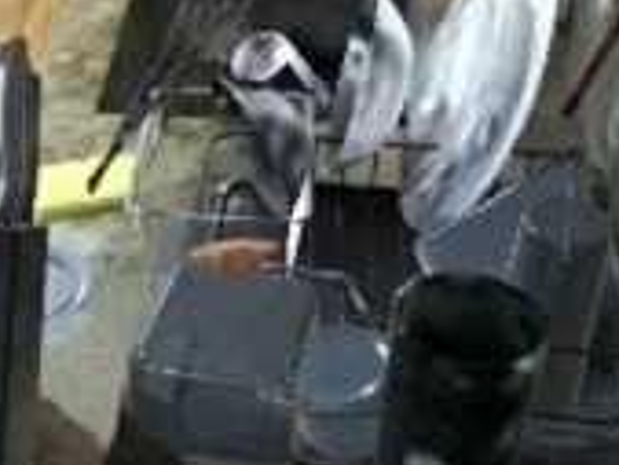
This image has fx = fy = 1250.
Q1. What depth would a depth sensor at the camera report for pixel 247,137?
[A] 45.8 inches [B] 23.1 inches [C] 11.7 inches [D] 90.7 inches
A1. A

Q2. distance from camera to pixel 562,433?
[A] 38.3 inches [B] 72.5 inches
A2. A

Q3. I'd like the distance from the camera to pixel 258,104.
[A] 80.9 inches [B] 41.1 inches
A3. B

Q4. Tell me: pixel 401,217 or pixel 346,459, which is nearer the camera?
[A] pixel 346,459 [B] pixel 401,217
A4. A

